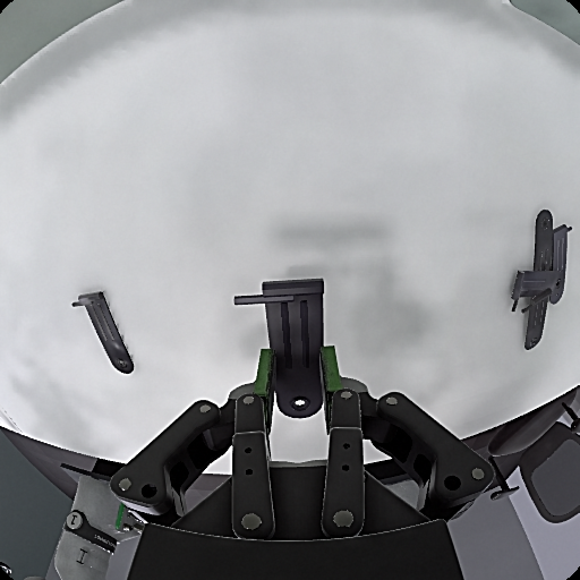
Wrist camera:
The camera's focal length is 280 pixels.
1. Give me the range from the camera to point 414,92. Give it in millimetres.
I'd say 157 mm.
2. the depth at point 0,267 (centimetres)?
I'd estimate 21 cm.
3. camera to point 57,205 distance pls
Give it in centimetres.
That's 18 cm.
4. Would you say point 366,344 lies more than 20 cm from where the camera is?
Yes
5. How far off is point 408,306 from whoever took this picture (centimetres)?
23 cm.
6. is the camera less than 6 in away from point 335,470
Yes
